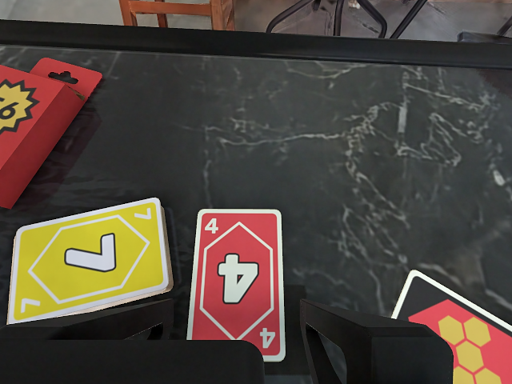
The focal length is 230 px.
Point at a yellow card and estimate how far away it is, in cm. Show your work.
Position in the image: (106, 242)
Edges: (12, 277), (164, 243)
Size in pixels = √((164 - 12)² + (277 - 243)²) = 156 px
Physical size ≈ 8.7 cm
Distance = focal length · physical size / size in pixels = 230 · 8.7 / 156 = 12.8 cm
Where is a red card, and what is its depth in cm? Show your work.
Position in the image: (229, 307)
Edges: (191, 285), (283, 285)
Size in pixels = 283 - 191 = 92 px
Physical size ≈ 5.6 cm
Distance = focal length · physical size / size in pixels = 230 · 5.6 / 92 = 14.0 cm
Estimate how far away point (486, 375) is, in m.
0.124
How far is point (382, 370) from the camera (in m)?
0.056
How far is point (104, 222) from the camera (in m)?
0.141
